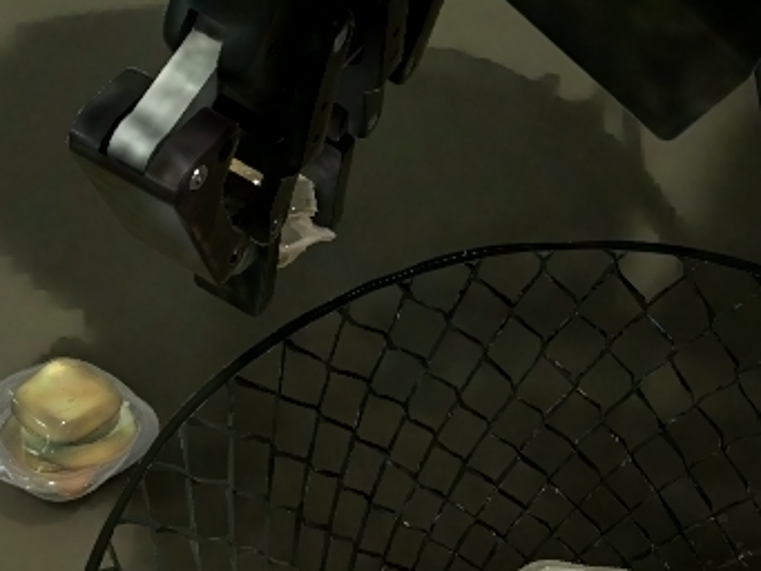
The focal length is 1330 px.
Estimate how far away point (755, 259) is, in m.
0.412
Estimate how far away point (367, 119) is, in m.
0.346
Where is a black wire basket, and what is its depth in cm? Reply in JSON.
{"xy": [92, 567], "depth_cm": 22.1}
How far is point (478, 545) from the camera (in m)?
0.344
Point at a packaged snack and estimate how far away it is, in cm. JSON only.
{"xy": [47, 418], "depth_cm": 32.9}
